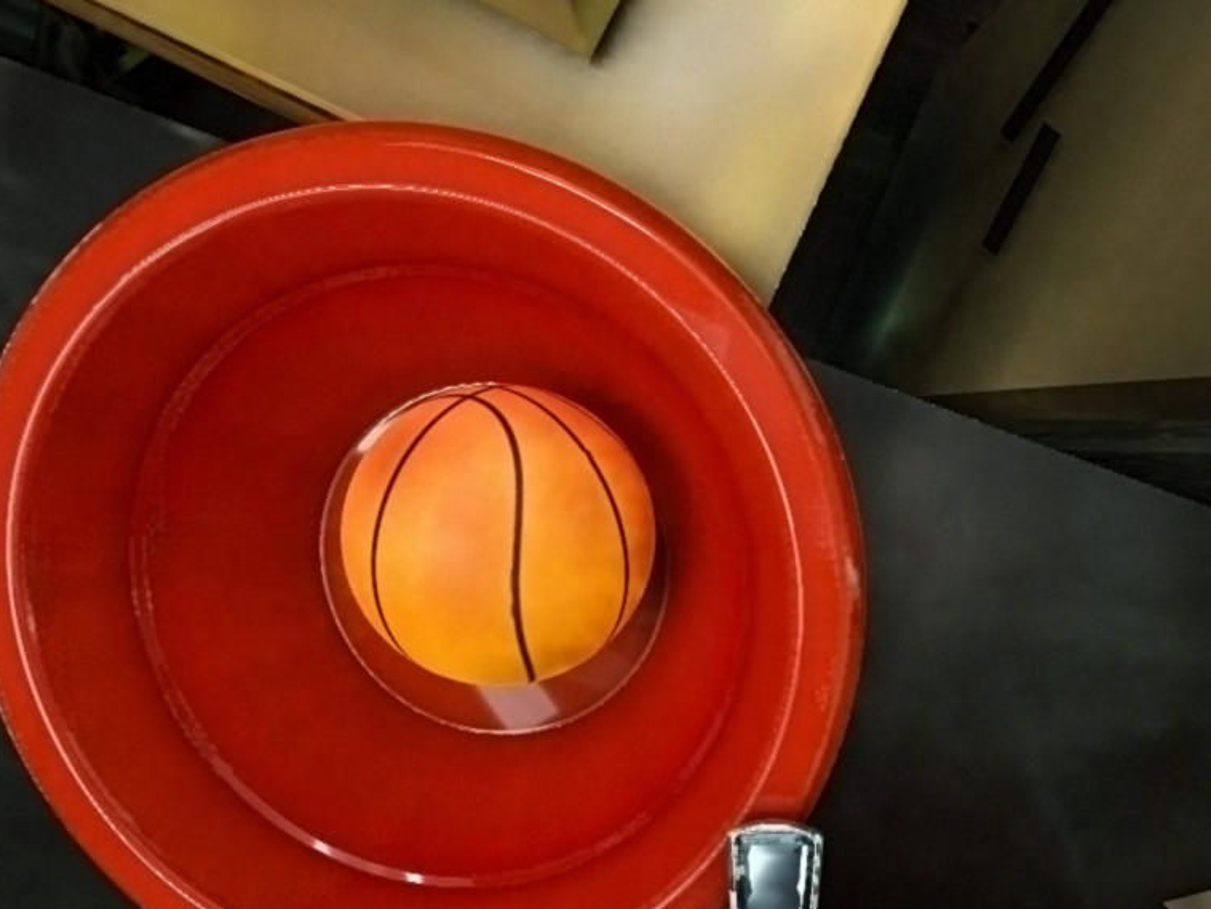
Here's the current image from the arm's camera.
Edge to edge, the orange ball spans 5.7 cm.
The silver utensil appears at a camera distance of 12.0 cm.
